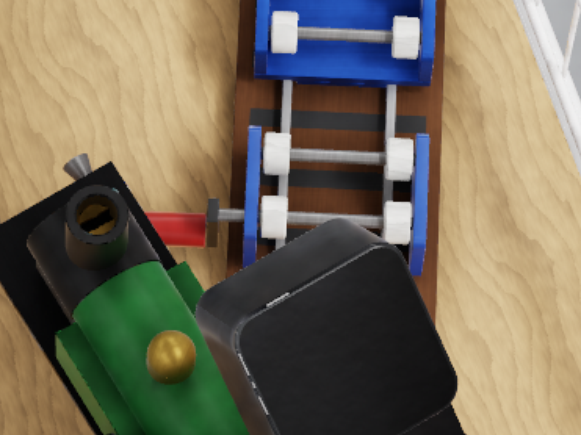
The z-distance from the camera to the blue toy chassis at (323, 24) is 4 ft.
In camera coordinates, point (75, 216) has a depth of 4 ft.
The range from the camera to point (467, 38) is 4 ft.
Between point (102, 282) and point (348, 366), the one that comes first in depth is point (348, 366).
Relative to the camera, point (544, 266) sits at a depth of 4 ft.
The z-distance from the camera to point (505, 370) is 4 ft.
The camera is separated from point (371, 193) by 4 ft.
